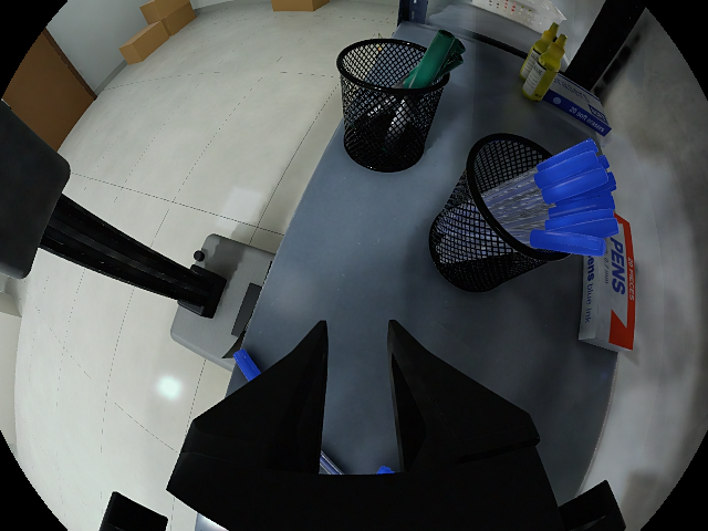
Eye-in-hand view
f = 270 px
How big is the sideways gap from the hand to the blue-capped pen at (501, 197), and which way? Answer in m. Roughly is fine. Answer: 0.10 to the right
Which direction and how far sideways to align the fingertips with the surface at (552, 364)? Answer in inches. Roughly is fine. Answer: 7 to the right
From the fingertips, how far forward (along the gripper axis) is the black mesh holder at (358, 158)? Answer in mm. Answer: 172
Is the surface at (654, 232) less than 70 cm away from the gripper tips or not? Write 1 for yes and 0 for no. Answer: 1
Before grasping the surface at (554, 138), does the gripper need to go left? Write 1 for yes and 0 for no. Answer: 0
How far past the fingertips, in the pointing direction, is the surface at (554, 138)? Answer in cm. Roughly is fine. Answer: 23
